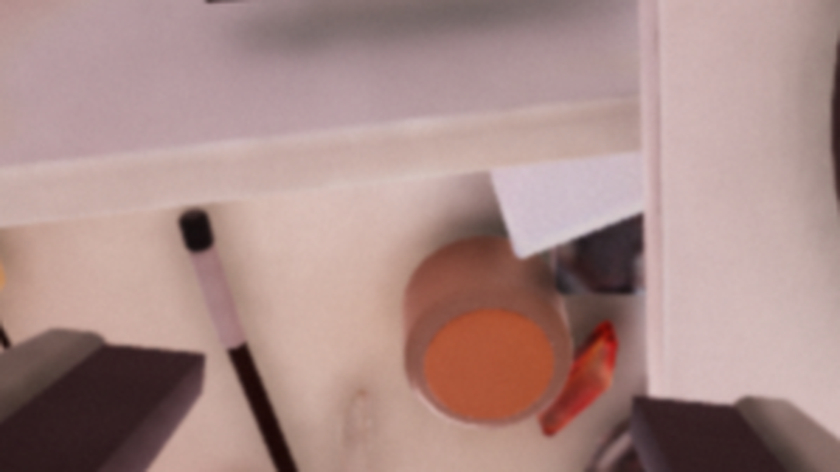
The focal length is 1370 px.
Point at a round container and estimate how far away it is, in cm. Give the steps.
Pixel: (462, 287)
Endpoints: (487, 236), (487, 429)
Apparent size = 429 - 236 = 193 px
Actual size ~ 5.0 cm
Depth = focal length * actual size / apparent size = 1370 * 5.0 / 193 = 35.5 cm
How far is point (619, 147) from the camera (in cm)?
23.8
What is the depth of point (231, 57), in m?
0.265
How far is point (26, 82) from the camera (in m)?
0.265
